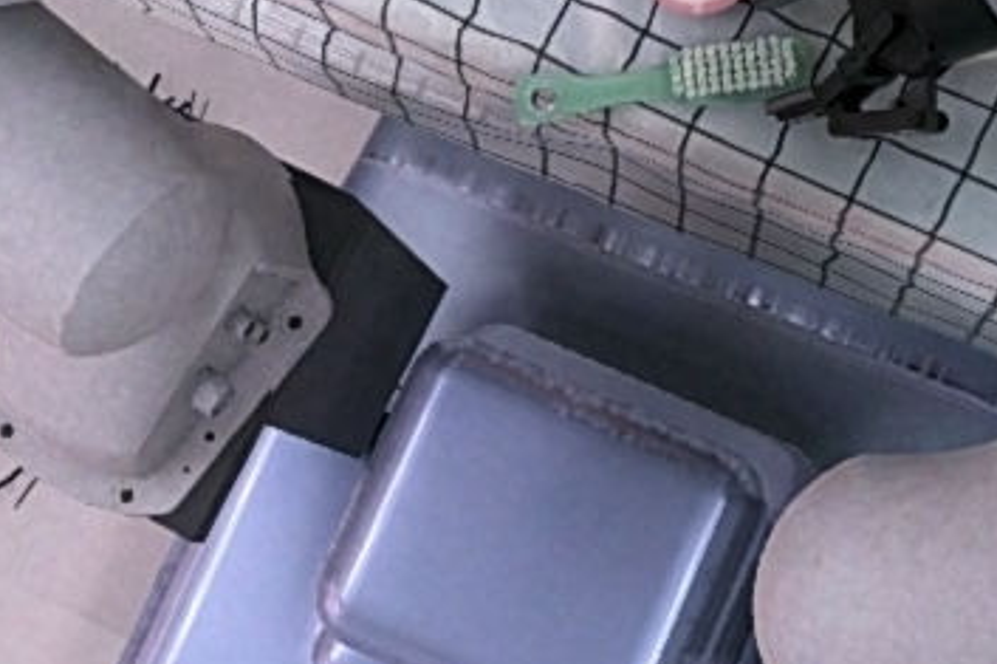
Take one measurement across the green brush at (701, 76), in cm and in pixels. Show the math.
True span: about 16.6 cm
Opposite edges: (514, 102), (813, 61)
Span in pixels = sqrt((813 - 514)^2 + (102 - 61)^2) = 302 px
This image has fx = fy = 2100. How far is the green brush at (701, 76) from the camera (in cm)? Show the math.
Distance from the camera = focal length * true span / span in pixels = 2100 * 16.6 / 302 = 115.4 cm
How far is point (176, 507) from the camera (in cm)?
115.6
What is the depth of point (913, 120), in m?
1.045
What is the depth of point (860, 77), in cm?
107.9
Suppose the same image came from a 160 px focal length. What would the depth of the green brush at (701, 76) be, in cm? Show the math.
Distance from the camera = focal length * true span / span in pixels = 160 * 16.6 / 302 = 8.8 cm
